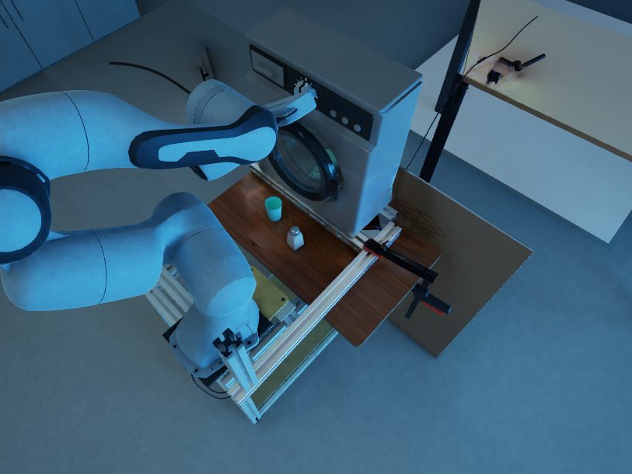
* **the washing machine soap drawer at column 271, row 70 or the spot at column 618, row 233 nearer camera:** washing machine soap drawer at column 271, row 70
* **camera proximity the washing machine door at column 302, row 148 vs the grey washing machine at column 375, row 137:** grey washing machine
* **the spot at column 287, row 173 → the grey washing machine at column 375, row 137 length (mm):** 355
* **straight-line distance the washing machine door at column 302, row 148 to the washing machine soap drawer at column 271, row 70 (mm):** 197
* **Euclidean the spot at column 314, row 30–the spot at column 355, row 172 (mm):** 329
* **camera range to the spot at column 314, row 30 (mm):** 929
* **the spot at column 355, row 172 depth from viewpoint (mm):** 955
